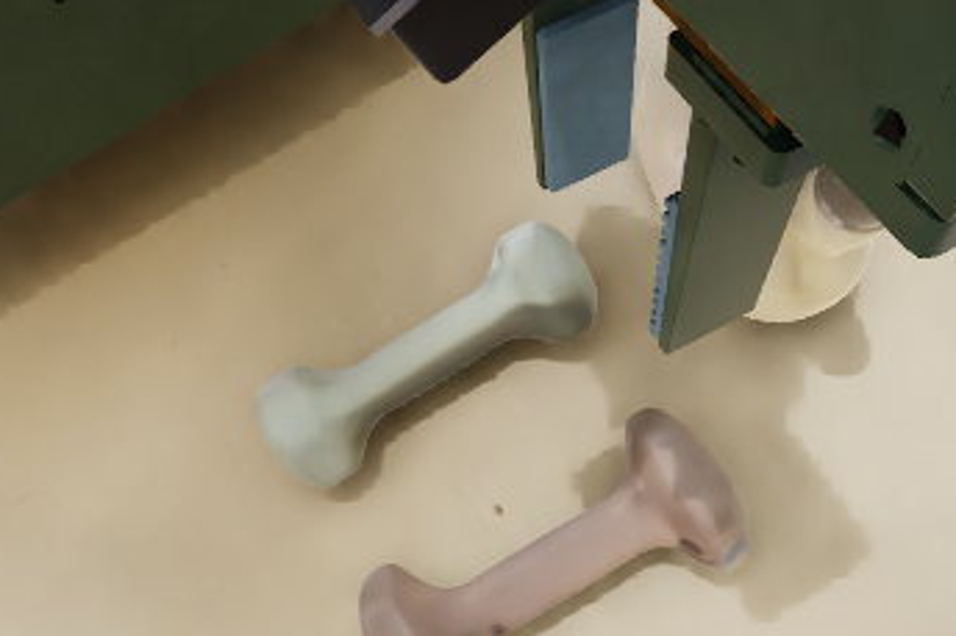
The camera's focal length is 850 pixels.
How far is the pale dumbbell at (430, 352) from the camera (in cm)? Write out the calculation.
Actual size ≈ 15.4 cm
Opposite edges: (272, 450), (583, 259)
Size in pixels = √((583 − 272)² + (450 − 259)²) = 365 px
Depth = focal length × actual size ÷ size in pixels = 850 × 15.4 ÷ 365 = 35.9 cm
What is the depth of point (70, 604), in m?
0.407
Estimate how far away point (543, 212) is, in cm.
42.2
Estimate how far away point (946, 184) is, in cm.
7.8
